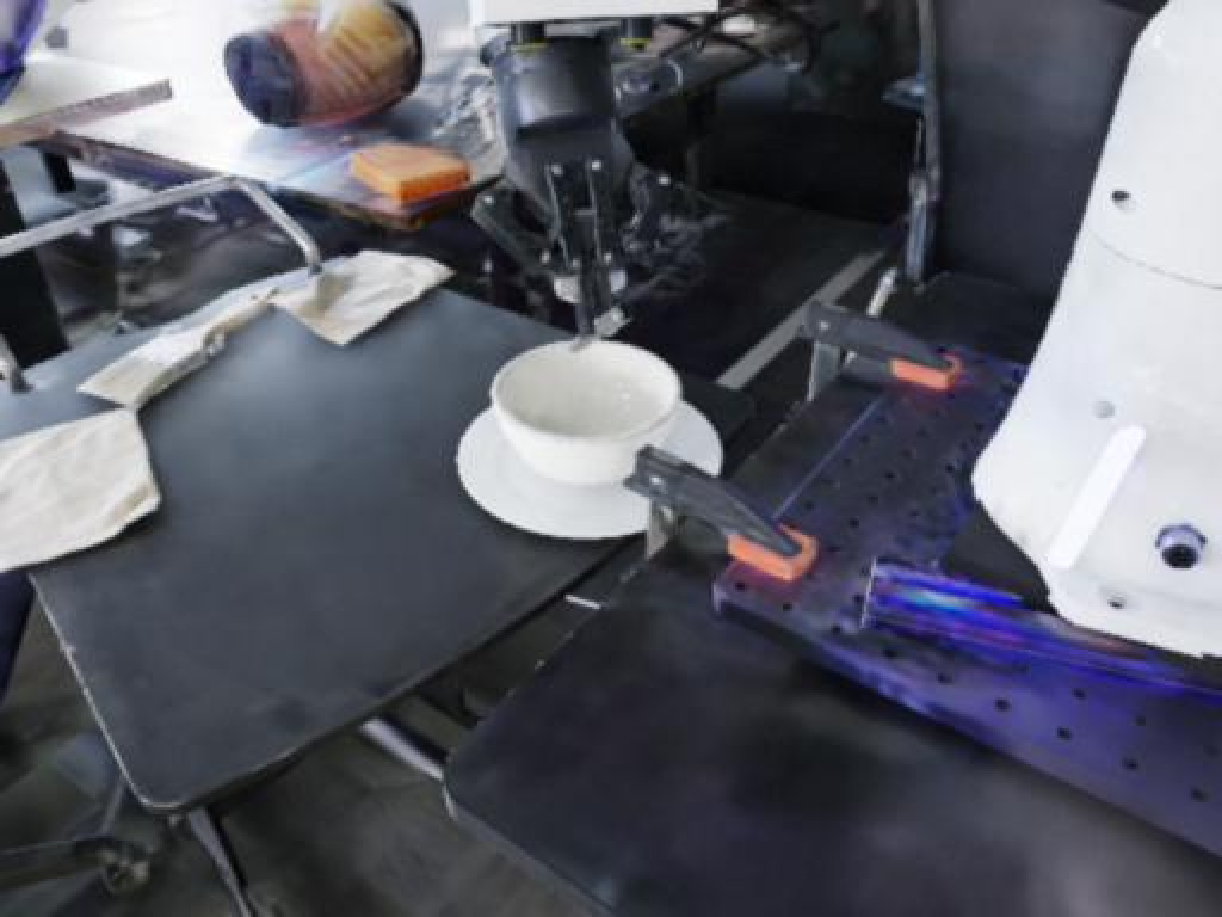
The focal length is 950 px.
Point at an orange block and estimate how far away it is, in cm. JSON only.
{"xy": [447, 165], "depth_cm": 151.7}
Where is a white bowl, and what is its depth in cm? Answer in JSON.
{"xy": [609, 380], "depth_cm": 72.1}
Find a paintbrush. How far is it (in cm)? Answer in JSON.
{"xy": [187, 349], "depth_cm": 80.9}
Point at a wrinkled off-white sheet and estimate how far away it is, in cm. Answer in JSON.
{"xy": [82, 471], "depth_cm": 69.1}
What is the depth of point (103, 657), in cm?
55.3
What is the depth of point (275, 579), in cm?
60.5
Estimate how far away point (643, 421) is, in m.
0.71
